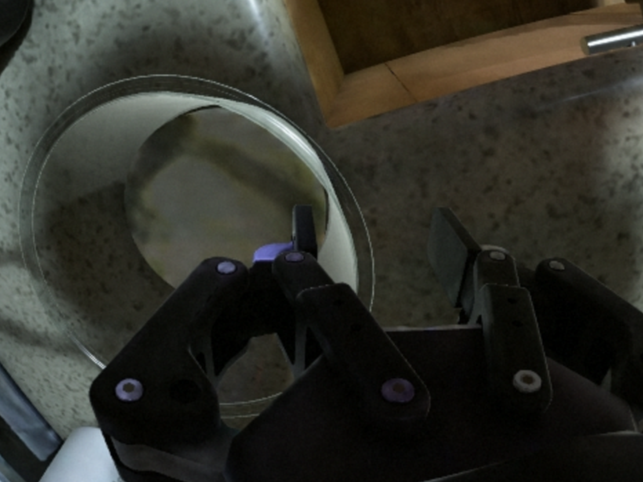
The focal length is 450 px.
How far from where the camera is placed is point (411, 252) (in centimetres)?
21.4

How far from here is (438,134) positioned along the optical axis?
0.622 ft

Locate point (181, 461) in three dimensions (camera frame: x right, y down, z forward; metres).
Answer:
(-0.025, 0.041, 0.073)

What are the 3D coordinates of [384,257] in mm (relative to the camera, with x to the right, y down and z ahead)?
(30, 8, 217)

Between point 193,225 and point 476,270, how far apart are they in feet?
0.415

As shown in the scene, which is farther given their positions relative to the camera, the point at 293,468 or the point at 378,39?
the point at 378,39

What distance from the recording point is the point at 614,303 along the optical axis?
4.16 inches

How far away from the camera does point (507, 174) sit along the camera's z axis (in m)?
0.193

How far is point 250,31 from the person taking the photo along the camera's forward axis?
176 mm

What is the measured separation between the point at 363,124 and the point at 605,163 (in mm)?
119

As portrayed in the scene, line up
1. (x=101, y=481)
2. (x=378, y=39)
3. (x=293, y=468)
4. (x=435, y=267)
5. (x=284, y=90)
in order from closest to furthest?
1. (x=293, y=468)
2. (x=435, y=267)
3. (x=284, y=90)
4. (x=101, y=481)
5. (x=378, y=39)

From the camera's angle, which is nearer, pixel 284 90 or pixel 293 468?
pixel 293 468

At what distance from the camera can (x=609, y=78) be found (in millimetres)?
170

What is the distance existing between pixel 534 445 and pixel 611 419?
21 mm

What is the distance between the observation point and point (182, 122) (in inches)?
6.99

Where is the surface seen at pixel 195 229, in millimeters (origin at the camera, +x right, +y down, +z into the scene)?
(-57, -5, 199)

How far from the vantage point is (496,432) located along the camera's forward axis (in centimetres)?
7.3

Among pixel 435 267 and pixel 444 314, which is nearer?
pixel 435 267

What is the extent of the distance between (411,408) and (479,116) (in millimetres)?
151

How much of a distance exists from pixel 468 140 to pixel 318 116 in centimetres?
6.8

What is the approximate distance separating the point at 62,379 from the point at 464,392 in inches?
12.03

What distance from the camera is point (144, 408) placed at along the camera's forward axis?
0.071 m

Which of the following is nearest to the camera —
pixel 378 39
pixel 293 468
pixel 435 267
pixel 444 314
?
pixel 293 468
